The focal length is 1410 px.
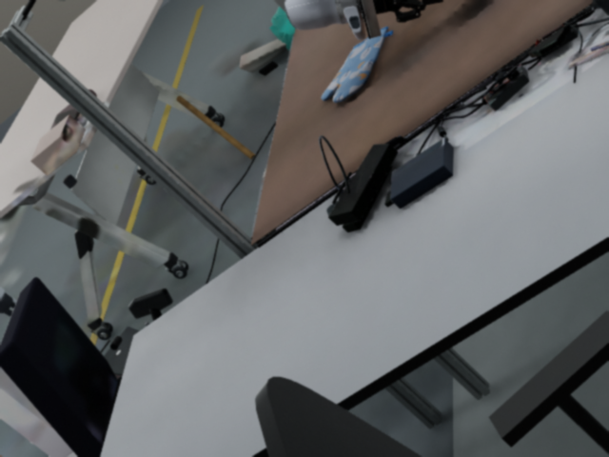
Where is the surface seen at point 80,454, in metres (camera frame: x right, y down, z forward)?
(-0.618, 0.623, 3.889)

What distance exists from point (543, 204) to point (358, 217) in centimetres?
55.2

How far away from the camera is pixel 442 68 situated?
128.62 inches

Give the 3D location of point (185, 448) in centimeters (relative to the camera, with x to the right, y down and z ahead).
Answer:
(-24.8, 45.8, 293.3)

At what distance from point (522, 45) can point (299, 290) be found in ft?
2.352

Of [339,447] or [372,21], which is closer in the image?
[339,447]

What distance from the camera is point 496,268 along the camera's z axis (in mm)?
2533

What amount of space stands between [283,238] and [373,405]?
2.873ft

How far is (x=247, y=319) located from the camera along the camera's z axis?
3.138m

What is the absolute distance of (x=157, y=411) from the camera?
124.10 inches

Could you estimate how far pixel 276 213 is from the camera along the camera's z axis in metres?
3.394

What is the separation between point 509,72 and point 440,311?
599mm

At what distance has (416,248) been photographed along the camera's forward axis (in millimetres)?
2799

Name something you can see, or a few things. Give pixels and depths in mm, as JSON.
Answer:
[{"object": "blue oven mitt", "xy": [350, 80], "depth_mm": 3573}, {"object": "big adapter", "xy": [370, 185], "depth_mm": 3046}, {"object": "flat rectangular box", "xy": [433, 158], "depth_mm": 2935}]

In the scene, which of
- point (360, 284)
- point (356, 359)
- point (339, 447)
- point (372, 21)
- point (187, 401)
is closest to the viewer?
point (339, 447)

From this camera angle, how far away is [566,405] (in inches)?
89.63

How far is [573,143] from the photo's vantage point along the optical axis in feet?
8.644

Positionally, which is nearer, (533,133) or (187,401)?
(533,133)
